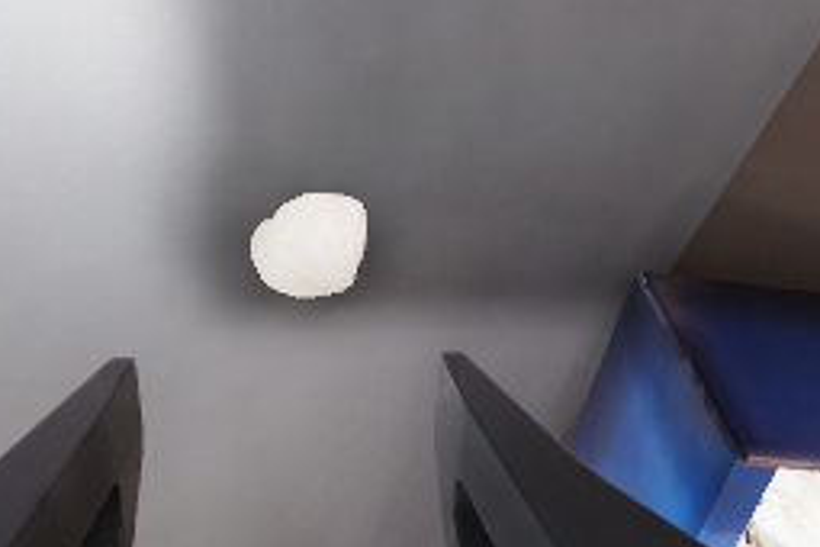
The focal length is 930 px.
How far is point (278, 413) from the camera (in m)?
0.164
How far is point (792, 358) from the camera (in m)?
0.137
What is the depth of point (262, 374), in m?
0.160
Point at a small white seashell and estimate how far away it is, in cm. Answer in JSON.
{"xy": [326, 249], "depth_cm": 14.1}
